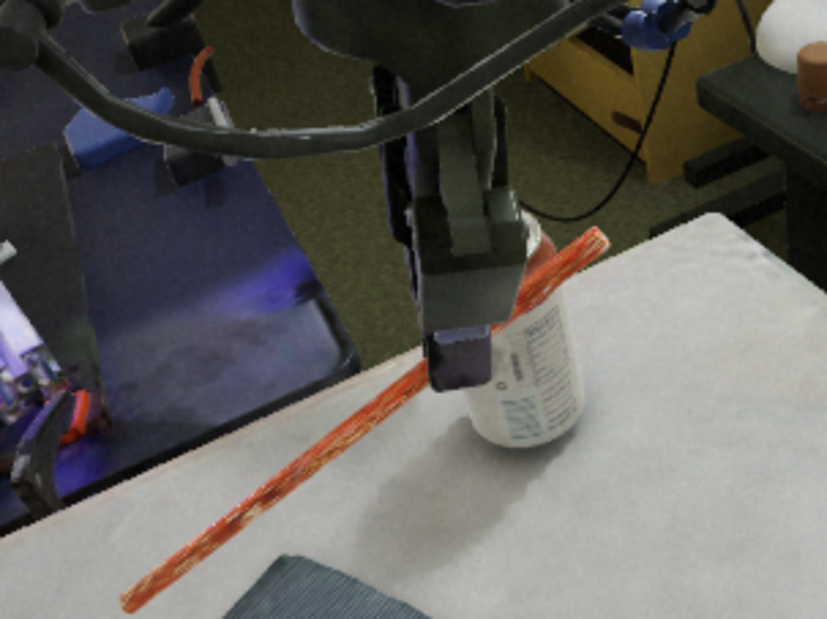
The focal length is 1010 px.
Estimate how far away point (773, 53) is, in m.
1.439
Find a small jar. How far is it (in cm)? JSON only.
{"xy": [811, 58], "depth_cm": 129.0}
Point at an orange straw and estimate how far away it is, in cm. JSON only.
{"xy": [290, 481], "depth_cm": 35.6}
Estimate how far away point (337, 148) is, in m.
0.174
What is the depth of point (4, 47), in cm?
15.4
